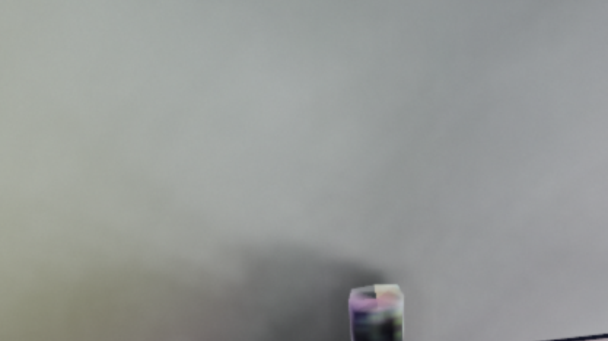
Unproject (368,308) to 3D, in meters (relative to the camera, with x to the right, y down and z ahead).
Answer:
(0.009, 0.019, 0.097)

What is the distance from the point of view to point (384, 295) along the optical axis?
0.10 m

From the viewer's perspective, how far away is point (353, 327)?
3.95 inches

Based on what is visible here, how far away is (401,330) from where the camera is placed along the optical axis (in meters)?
0.10

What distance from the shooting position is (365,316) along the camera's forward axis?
0.10 meters

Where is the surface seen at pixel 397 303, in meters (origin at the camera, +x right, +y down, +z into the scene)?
(0.013, 0.018, 0.098)

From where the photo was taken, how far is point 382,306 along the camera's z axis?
0.10 meters

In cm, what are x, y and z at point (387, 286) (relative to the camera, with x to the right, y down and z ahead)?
(1.2, 1.6, 10.0)

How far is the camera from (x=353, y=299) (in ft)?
0.32

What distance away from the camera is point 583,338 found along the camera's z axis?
109mm

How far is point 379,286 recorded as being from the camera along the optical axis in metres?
0.10

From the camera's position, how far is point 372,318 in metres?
0.10
